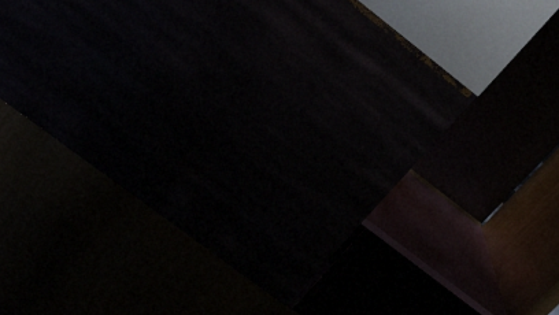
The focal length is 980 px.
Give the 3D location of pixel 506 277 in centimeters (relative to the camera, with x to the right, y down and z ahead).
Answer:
(36.7, 19.4, 158.4)

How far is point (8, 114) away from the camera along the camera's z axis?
139.9 cm

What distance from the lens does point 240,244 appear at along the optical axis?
4.739 feet

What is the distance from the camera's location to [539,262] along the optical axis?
1.521 metres

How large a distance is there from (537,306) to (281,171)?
43.1cm

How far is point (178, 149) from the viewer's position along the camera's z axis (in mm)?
1399

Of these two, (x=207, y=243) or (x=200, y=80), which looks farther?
(x=207, y=243)

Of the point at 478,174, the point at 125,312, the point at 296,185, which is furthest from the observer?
the point at 478,174

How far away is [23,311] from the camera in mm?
1513

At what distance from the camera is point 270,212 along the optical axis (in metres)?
1.423

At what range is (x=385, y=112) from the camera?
1357 millimetres

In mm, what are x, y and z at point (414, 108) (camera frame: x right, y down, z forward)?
(186, -67, 1351)

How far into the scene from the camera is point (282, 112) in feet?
4.488

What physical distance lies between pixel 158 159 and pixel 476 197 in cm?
66.0

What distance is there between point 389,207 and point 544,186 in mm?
322

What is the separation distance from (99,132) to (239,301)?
0.331 metres

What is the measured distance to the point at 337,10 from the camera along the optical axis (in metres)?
1.311

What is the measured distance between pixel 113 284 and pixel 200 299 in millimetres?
135

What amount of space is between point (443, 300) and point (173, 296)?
1.331 feet

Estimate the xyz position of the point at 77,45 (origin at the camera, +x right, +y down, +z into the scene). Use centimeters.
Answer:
(-28.0, -15.5, 135.6)

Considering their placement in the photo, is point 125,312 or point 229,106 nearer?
point 229,106

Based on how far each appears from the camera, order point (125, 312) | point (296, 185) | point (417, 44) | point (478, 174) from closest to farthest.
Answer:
point (417, 44) → point (296, 185) → point (125, 312) → point (478, 174)

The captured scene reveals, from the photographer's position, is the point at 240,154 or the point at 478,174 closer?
the point at 240,154
